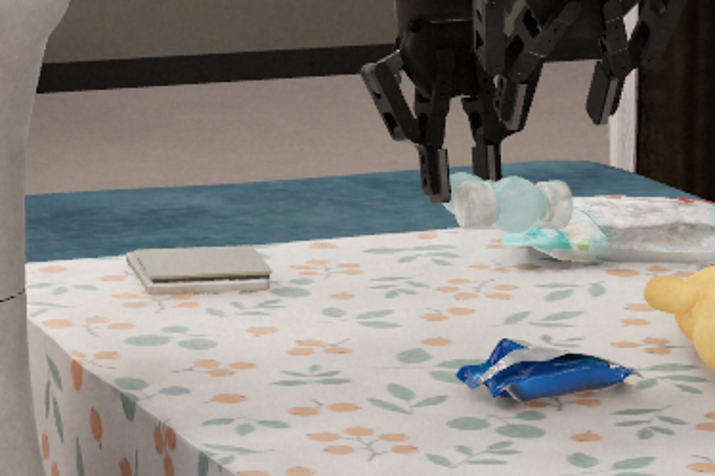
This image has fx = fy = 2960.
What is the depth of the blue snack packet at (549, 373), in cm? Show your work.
Real span ≈ 3.5 cm
Edge pixels: (545, 399), (554, 350)
Span in the image = √((554 − 545)² + (399 − 350)²) = 50 px
Distance = focal length × real span ÷ span in the image = 2960 × 3.5 ÷ 50 = 207.2 cm
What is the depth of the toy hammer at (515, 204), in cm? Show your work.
Real span ≈ 8.2 cm
Edge pixels: (451, 200), (573, 209)
Span in the image = √((573 − 451)² + (209 − 200)²) = 122 px
Distance = focal length × real span ÷ span in the image = 2960 × 8.2 ÷ 122 = 199.0 cm
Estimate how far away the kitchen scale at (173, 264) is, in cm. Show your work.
Real span ≈ 11.2 cm
Edge pixels: (134, 272), (269, 267)
Span in the image = √((269 − 134)² + (272 − 267)²) = 135 px
Distance = focal length × real span ÷ span in the image = 2960 × 11.2 ÷ 135 = 245.6 cm
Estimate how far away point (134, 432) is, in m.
2.016
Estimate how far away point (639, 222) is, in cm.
246.0
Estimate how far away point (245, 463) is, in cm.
186.5
